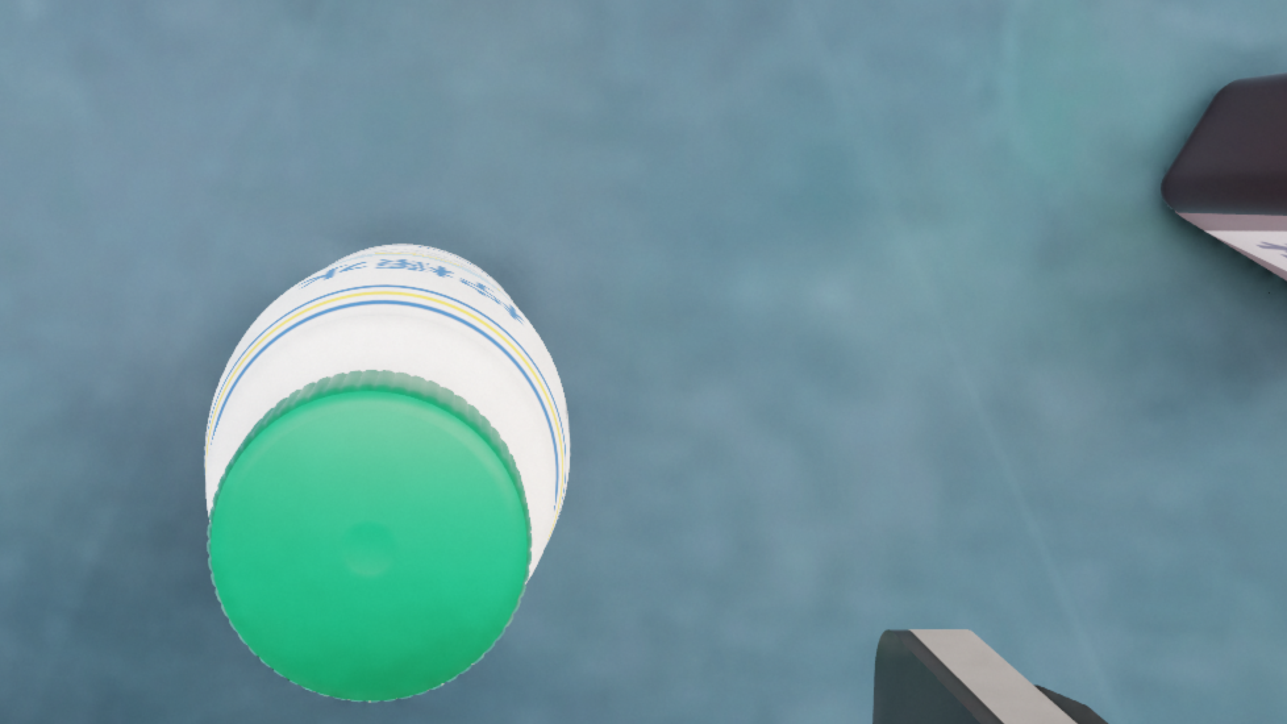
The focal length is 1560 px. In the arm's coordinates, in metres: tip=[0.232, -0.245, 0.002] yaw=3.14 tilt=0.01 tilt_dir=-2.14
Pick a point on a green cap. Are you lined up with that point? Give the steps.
Green cap: at (345, 543)
Going straight down, the gripper lands at: (397, 567)
Offset right in the image ≈ -0.007 m
Offset up in the image ≈ 0.003 m
Image right, in the arm's axes = (cos(yaw), sin(yaw)) = (cos(3.14), sin(3.14)) = (-1.000, 0.002)
Image up, in the arm's axes = (-sin(yaw), cos(yaw)) = (-0.002, -1.000)
Move = offset right × image right + offset up × image up = -0.007 × (-1.000, 0.002) + 0.003 × (-0.002, -1.000) = (0.007, -0.003) m
New position = tip + move = (0.232, -0.245) + (0.007, -0.003) = (0.239, -0.248) m
Distance to move = √(0.007² + (-0.003)²) = 0.008 m
Lined up (within 0.02 m)? 0.008 < 0.02, so yes
